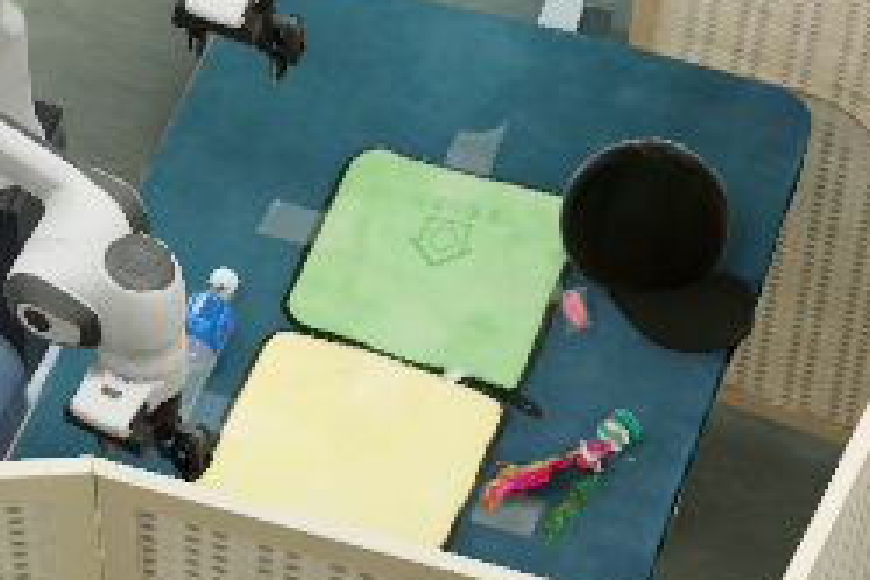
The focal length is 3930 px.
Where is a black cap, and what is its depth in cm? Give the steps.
Pixel: (641, 218)
Edges: (623, 143), (680, 352)
Span in the image = √((680 - 623)² + (352 - 143)²) = 217 px
True span ≈ 24.7 cm
Depth = focal length × true span / span in the image = 3930 × 24.7 / 217 = 447.3 cm
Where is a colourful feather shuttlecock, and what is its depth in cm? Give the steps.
Pixel: (620, 431)
Edges: (489, 501), (639, 424)
Span in the image = √((639 - 489)² + (501 - 424)²) = 169 px
True span ≈ 19.1 cm
Depth = focal length × true span / span in the image = 3930 × 19.1 / 169 = 444.2 cm
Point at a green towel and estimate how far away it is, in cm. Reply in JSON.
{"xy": [490, 270], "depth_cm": 452.7}
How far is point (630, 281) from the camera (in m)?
4.473
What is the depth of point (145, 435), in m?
3.887
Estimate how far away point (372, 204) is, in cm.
459.6
